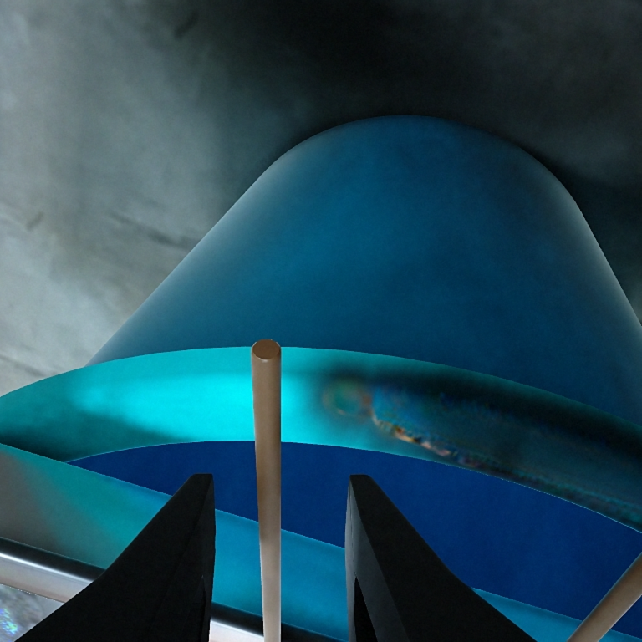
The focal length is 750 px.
Lining up the fingers on the spot at <561, 581> means moving them 0.159 m to the right and 0.272 m down.
The Euclidean distance from the gripper fingertips to the spot at <324, 402> is 0.060 m.
Seen from the camera, the spot at <93, 140> lies at a depth of 0.504 m.
To reach the spot at <93, 140>, the hand has to go left.
